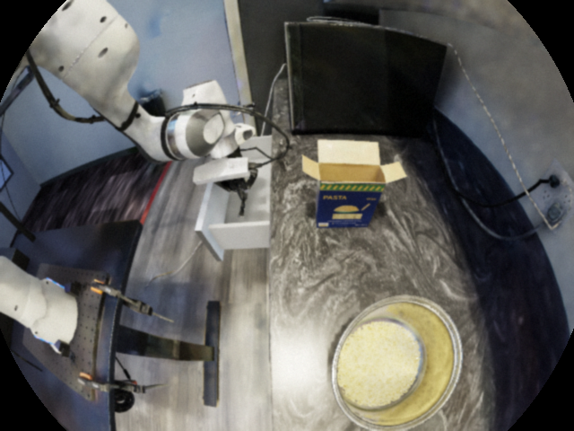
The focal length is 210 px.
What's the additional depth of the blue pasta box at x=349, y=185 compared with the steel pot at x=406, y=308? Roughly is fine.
3 inches
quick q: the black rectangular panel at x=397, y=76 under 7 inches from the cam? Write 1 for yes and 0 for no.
0
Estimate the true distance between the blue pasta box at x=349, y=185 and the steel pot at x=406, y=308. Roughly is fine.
8 inches
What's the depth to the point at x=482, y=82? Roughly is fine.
13 inches
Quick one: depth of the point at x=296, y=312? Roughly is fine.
13 inches
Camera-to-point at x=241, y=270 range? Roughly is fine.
51 inches
